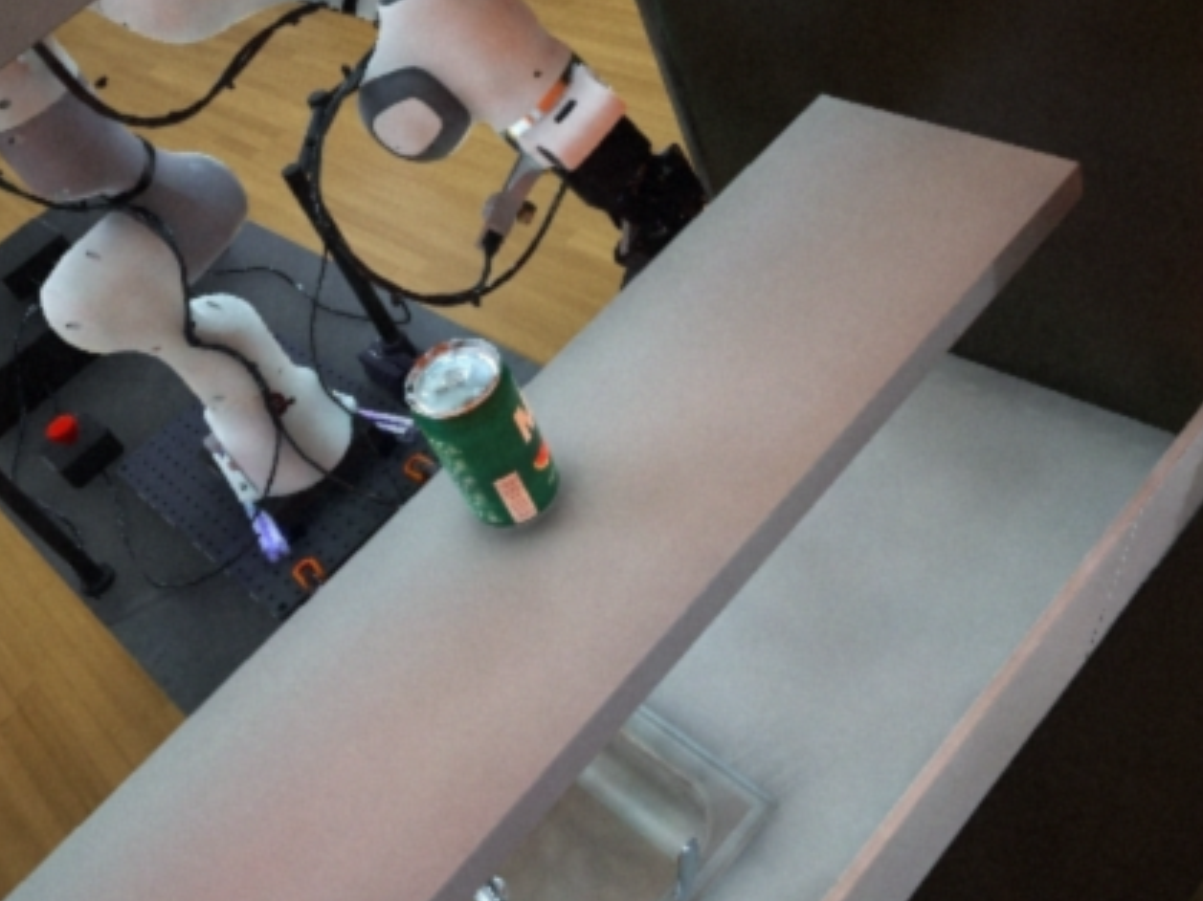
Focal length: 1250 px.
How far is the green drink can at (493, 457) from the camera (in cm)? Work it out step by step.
Actual size ≈ 11.1 cm
Edge pixels: (438, 347), (527, 524)
Apparent size = √((527 − 438)² + (524 − 347)²) = 198 px
Depth = focal length × actual size / apparent size = 1250 × 11.1 / 198 = 70.1 cm
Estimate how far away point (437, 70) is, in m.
0.952
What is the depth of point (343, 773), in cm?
64.2
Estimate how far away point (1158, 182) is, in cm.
100.3
